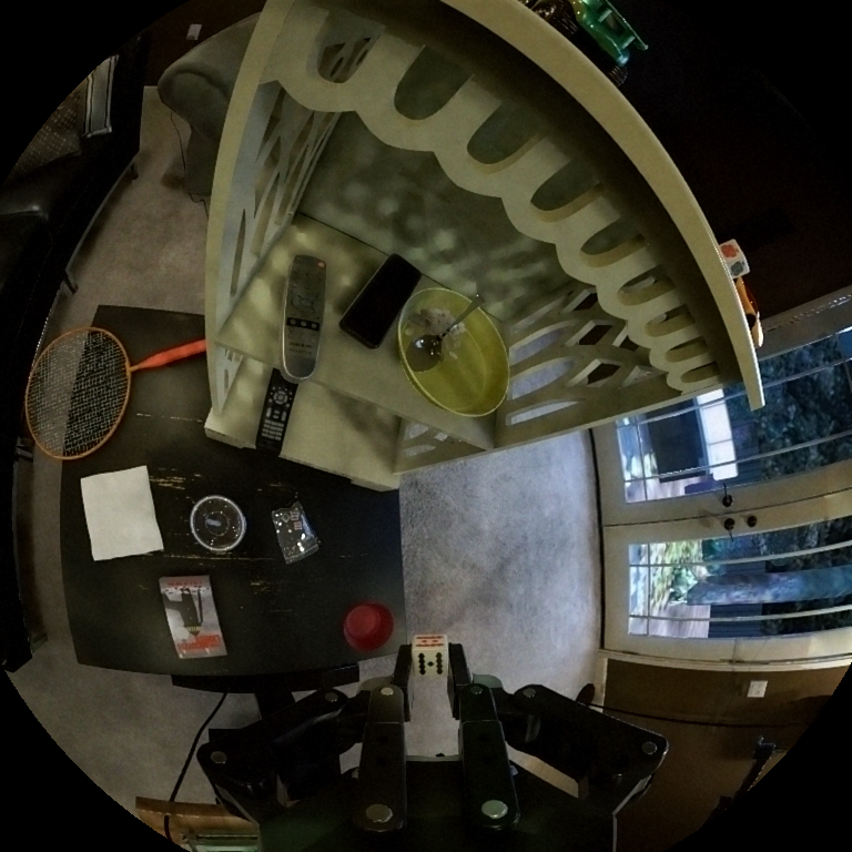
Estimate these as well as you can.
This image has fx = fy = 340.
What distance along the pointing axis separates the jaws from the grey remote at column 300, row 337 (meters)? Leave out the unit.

0.153

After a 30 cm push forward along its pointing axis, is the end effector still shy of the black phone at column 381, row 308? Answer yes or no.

No.

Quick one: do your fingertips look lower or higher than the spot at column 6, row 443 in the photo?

Lower.

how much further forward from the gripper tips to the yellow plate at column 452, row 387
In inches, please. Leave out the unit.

11.1

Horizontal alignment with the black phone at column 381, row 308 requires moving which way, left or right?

left

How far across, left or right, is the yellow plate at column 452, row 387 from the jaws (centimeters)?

right by 3.2

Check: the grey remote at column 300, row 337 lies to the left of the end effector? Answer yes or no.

Yes.

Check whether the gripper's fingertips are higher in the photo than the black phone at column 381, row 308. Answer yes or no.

No.

